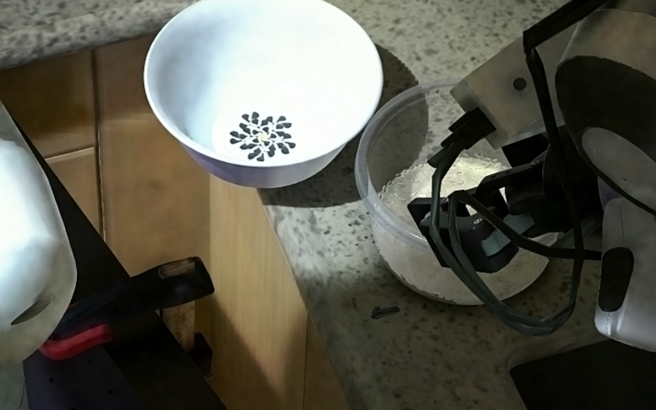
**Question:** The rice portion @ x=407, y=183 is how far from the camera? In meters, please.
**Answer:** 1.59

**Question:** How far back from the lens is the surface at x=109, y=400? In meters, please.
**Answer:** 1.49

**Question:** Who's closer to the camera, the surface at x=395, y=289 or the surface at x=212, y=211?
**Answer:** surface at x=395, y=289

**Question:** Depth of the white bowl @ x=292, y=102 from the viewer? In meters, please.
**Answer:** 1.64

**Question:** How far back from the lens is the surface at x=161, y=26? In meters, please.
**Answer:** 1.70

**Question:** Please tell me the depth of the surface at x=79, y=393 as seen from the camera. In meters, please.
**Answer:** 1.49

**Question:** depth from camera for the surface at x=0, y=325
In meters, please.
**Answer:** 1.06

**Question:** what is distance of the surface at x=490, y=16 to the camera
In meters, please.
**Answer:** 1.70

